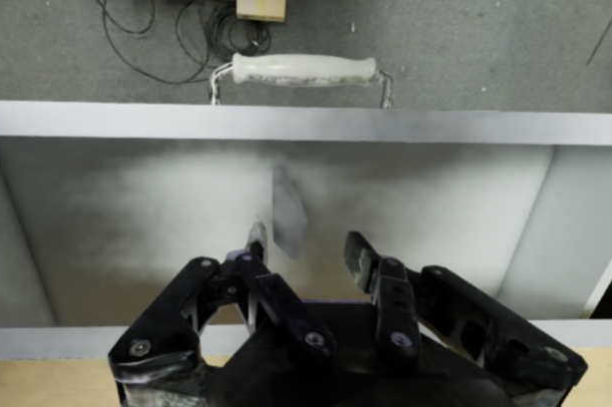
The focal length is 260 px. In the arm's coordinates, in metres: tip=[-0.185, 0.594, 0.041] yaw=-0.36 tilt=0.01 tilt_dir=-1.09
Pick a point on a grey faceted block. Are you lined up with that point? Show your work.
Grey faceted block: pixel (293, 216)
Going straight down, the gripper lands at: (300, 230)
Gap right in the picture ≈ -0.006 m
Gap up in the picture ≈ 0.011 m
Picture right, in the arm's axes = (cos(yaw), sin(yaw)) = (cos(-0.36), sin(-0.36)) = (0.936, -0.352)
Picture up, in the arm's axes = (-sin(yaw), cos(yaw)) = (0.352, 0.936)
Move = gap right × picture right + gap up × picture up = -0.006 × (0.936, -0.352) + 0.011 × (0.352, 0.936) = (-0.002, 0.012) m
New position = tip + move = (-0.185, 0.594) + (-0.002, 0.012) = (-0.187, 0.606) m
Distance to move = √((-0.002)² + 0.012²) = 0.012 m
Lined up (within 0.02 m)? 0.012 < 0.02, so yes
